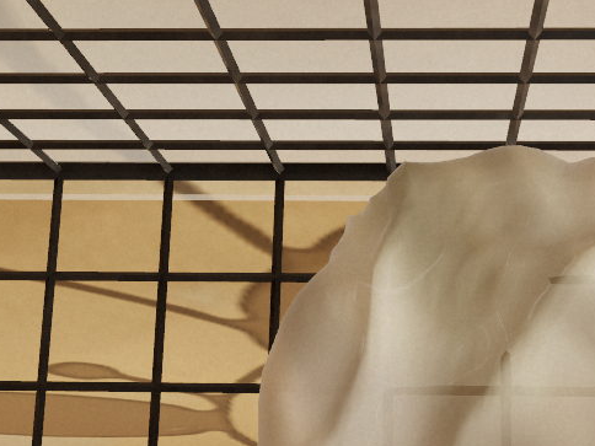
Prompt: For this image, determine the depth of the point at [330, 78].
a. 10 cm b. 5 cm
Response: a

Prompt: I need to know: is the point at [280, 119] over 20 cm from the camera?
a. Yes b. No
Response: b

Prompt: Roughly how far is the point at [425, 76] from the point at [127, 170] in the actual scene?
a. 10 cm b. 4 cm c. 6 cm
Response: b

